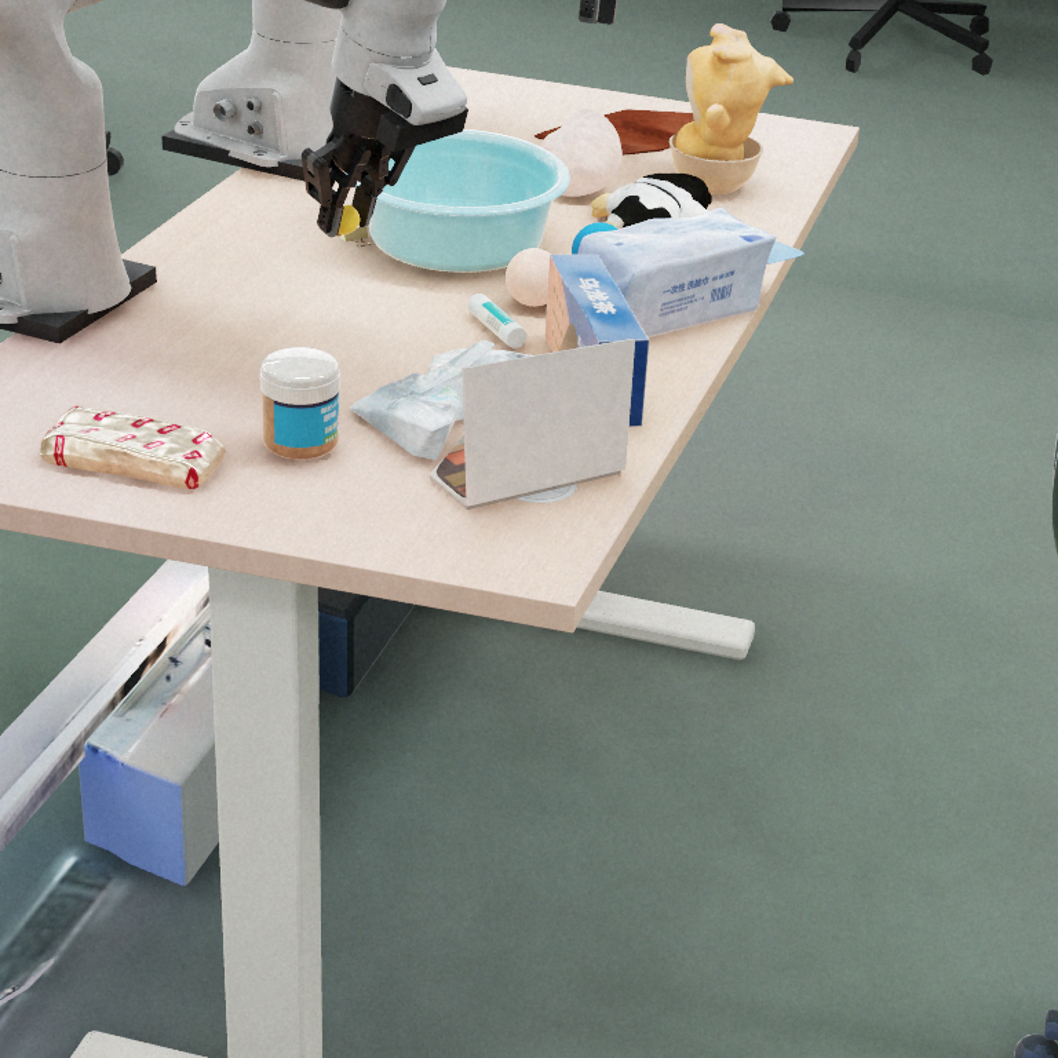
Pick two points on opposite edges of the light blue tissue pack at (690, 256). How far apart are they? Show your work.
Real size ~ 11.6 cm
Edges: (681, 217), (707, 322)
Apparent size = sqrt((707 - 681)**2 + (322 - 217)**2) = 108 px
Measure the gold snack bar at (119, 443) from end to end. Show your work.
Real size ~ 15.2 cm
Edges: (47, 431), (221, 462)
Apparent size = sqrt((221 - 47)**2 + (462 - 431)**2) = 177 px
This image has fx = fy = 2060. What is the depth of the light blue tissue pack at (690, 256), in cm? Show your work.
Distance from the camera = focal length * real size / apparent size = 2060 * 11.6 / 108 = 221.3 cm
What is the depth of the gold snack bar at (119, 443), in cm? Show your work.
Distance from the camera = focal length * real size / apparent size = 2060 * 15.2 / 177 = 176.9 cm
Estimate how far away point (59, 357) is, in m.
1.984
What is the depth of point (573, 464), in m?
1.841
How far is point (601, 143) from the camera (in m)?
2.416
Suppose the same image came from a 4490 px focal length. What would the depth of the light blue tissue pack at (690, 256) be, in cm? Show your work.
Distance from the camera = focal length * real size / apparent size = 4490 * 11.6 / 108 = 482.3 cm
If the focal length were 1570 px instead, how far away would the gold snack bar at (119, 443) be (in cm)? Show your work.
Distance from the camera = focal length * real size / apparent size = 1570 * 15.2 / 177 = 134.8 cm
